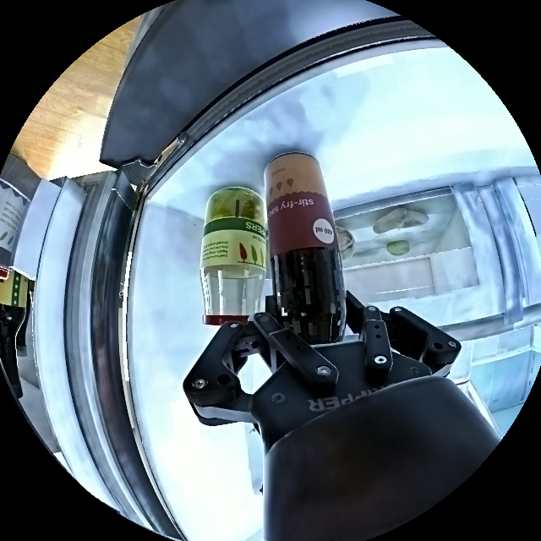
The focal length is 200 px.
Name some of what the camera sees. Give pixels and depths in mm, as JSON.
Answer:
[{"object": "sauce bottle", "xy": [311, 273], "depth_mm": 131}, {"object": "red-lidded jar", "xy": [232, 264], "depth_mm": 187}]

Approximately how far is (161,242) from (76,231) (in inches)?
4.64

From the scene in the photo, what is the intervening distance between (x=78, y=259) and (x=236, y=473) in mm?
437

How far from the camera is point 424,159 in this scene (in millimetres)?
142

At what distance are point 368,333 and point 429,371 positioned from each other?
38 millimetres

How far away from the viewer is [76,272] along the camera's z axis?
0.135 meters

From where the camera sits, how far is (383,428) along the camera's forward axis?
26 millimetres

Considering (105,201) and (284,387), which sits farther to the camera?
(105,201)

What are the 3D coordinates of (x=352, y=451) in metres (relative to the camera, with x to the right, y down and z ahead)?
(0.016, 0.035, 0.024)

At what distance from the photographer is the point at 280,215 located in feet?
0.487

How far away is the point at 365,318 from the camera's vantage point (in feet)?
0.357

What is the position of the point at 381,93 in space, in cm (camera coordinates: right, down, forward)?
(8.2, -13.0, 8.7)

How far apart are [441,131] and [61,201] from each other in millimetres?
378

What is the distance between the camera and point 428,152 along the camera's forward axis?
0.428 feet

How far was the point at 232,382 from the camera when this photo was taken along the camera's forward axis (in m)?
0.068

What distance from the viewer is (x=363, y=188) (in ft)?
0.701

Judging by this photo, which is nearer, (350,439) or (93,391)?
(350,439)
